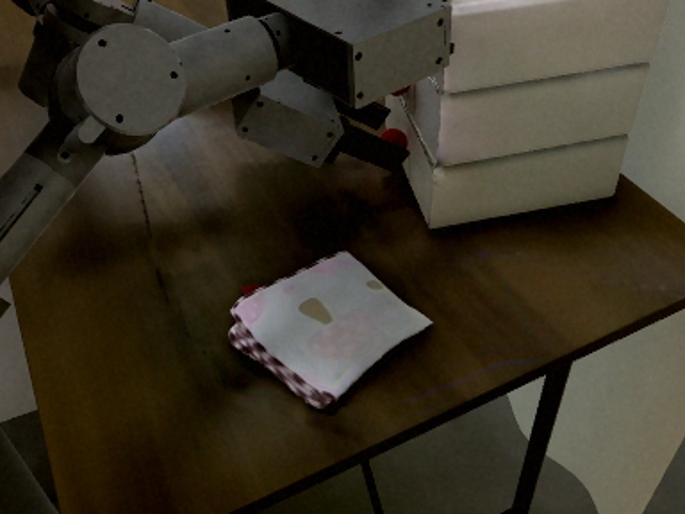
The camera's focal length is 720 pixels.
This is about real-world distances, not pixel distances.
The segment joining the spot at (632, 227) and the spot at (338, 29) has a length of 39.4 centimetres.
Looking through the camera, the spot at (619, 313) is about 61.6 centimetres away.
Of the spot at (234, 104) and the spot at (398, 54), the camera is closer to the spot at (398, 54).
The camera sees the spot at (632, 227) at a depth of 69.3 centimetres.
